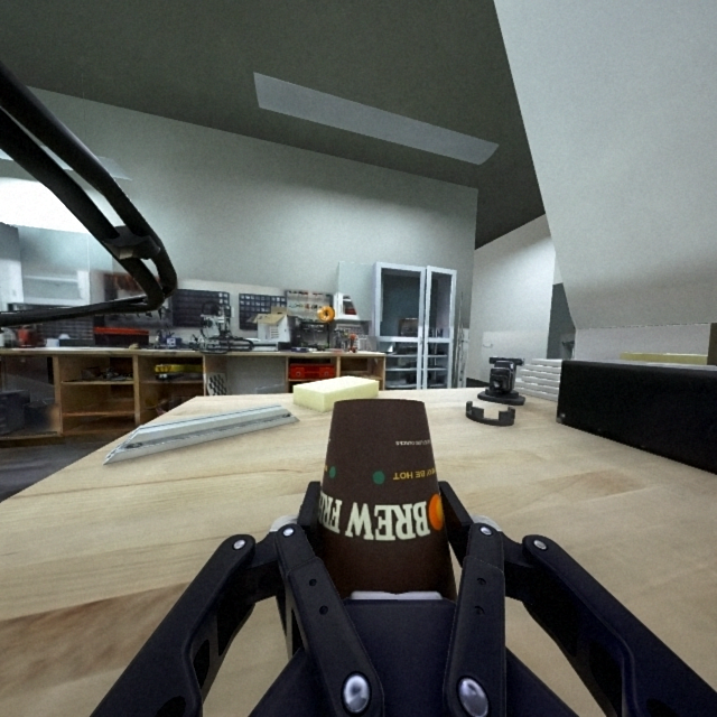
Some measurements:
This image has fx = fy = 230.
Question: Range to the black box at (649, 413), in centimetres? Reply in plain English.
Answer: The camera is separated from the black box at (649, 413) by 40.1 centimeters.

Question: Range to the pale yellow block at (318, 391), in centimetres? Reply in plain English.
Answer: The camera is separated from the pale yellow block at (318, 391) by 58.2 centimeters.

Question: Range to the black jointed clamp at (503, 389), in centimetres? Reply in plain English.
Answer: The camera is separated from the black jointed clamp at (503, 389) by 69.4 centimeters.

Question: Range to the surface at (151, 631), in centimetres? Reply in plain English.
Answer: The camera is separated from the surface at (151, 631) by 14.2 centimeters.

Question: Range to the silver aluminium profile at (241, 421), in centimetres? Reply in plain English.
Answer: The camera is separated from the silver aluminium profile at (241, 421) by 43.3 centimeters.

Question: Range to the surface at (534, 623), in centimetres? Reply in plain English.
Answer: The camera is separated from the surface at (534, 623) by 15.1 centimeters.

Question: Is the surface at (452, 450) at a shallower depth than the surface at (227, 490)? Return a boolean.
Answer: False

